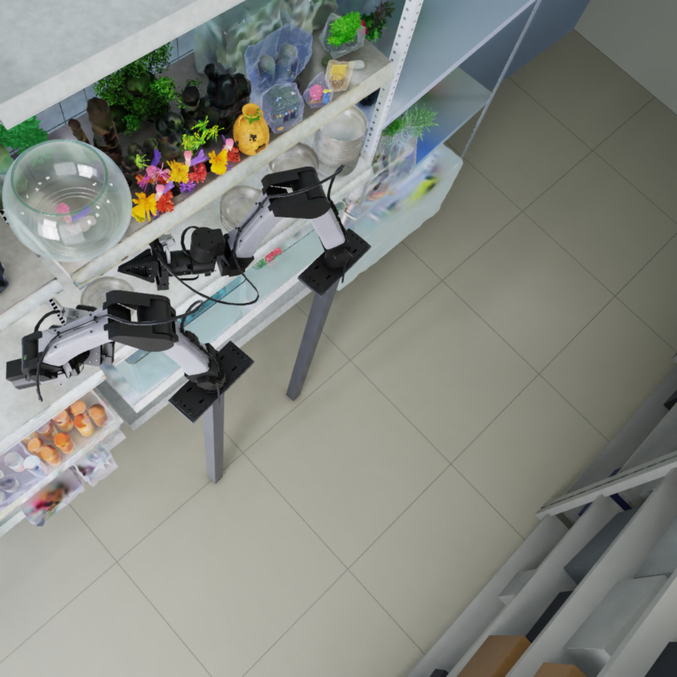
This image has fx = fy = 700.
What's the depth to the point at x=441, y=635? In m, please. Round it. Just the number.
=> 2.5
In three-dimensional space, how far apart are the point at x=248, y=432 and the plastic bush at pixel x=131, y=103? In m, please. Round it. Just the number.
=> 1.6
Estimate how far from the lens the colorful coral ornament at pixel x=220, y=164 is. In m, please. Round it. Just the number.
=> 1.4
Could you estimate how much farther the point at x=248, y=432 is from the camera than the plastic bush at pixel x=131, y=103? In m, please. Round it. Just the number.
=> 1.4
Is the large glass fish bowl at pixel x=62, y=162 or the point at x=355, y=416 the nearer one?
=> large glass fish bowl at pixel x=62, y=162
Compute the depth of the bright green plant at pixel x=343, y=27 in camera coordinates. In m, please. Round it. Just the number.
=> 1.5
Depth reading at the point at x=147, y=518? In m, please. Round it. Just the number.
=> 2.6
